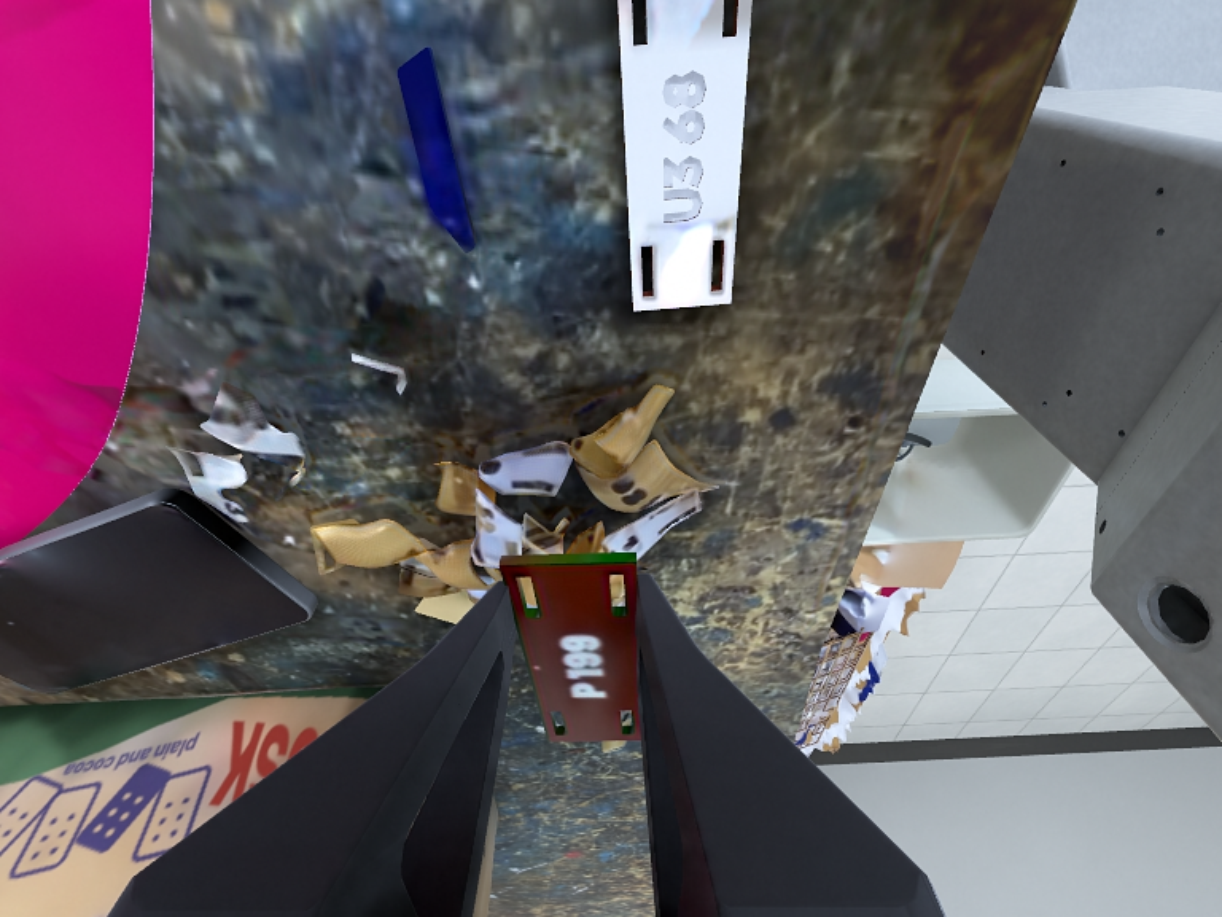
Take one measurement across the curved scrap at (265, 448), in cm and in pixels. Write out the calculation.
Real span ≈ 4.0 cm
Endpoints: (216, 400), (298, 481)
Span in the image = √((298 - 216)² + (481 - 400)²) = 115 px
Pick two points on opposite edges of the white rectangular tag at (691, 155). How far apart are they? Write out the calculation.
Real span ≈ 2.9 cm
Endpoints: (625, 155), (741, 155)
Span in the image = 741 - 625 = 116 px
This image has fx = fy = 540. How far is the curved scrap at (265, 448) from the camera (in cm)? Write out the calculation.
Distance = focal length × real span / span in the image = 540 × 4.0 / 115 = 18.8 cm
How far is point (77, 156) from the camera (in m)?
0.133
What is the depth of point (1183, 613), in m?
0.265
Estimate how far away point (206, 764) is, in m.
0.264
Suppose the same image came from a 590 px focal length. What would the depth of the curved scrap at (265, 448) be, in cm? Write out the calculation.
Distance = focal length × real span / span in the image = 590 × 4.0 / 115 = 20.5 cm
